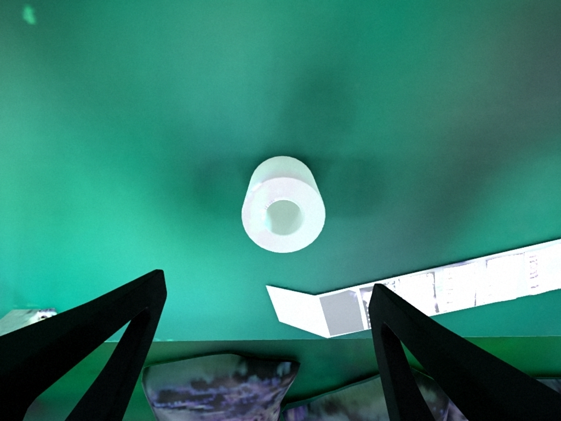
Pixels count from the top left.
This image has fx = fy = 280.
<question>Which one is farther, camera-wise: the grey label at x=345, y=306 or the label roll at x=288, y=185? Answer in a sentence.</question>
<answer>The more distant is the grey label.</answer>
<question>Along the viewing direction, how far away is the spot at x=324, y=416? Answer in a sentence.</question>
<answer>I'd say 365 millimetres.</answer>
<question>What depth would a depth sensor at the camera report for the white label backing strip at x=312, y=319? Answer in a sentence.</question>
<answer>It's about 310 millimetres away.</answer>
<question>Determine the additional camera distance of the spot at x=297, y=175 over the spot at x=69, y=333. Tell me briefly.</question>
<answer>Just about 130 millimetres.</answer>
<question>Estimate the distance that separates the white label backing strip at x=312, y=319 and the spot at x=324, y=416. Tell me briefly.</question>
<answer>Approximately 156 millimetres.</answer>
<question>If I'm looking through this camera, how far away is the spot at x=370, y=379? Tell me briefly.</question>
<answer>Maybe 368 millimetres.</answer>
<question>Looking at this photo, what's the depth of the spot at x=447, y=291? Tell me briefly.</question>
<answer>Looks like 295 millimetres.</answer>
